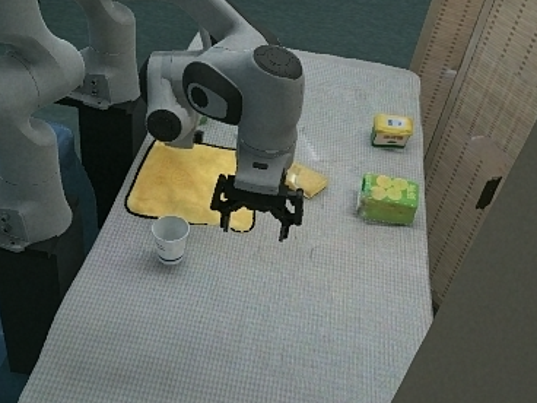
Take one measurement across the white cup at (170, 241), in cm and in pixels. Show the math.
Real span ≈ 9.9 cm
Edge pixels: (170, 215), (170, 264)
Apparent span = 264 − 215 = 49 px
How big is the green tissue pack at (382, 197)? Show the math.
Real span ≈ 13.7 cm
Edge pixels: (357, 193), (417, 203)
Apparent span = √((417 − 357)² + (203 − 193)²) = 61 px
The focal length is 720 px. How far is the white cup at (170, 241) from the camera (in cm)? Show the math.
Depth = focal length × real span / apparent span = 720 × 9.9 / 49 = 145.5 cm
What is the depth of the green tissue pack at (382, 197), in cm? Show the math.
Depth = focal length × real span / apparent span = 720 × 13.7 / 61 = 161.7 cm
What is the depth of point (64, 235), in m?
1.470
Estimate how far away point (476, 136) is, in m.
2.090
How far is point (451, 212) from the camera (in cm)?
224.7
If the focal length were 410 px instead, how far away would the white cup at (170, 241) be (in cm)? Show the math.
Depth = focal length × real span / apparent span = 410 × 9.9 / 49 = 82.8 cm
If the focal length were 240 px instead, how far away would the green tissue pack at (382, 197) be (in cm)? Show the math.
Depth = focal length × real span / apparent span = 240 × 13.7 / 61 = 53.9 cm
